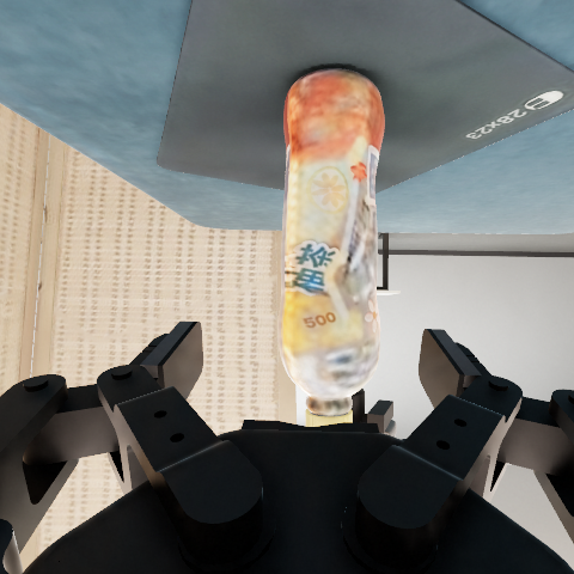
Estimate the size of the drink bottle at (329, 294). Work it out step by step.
Real span: about 20.1 cm
Edges: (327, 417), (334, 68)
Apparent span = sqrt((334 - 327)^2 + (417 - 68)^2) = 349 px
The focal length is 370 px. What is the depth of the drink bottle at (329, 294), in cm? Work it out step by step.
Depth = focal length * real span / apparent span = 370 * 20.1 / 349 = 21.3 cm
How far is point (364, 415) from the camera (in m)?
0.604
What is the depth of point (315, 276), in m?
0.209
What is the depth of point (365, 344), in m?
0.211
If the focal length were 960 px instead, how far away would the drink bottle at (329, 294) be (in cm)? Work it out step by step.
Depth = focal length * real span / apparent span = 960 * 20.1 / 349 = 55.3 cm
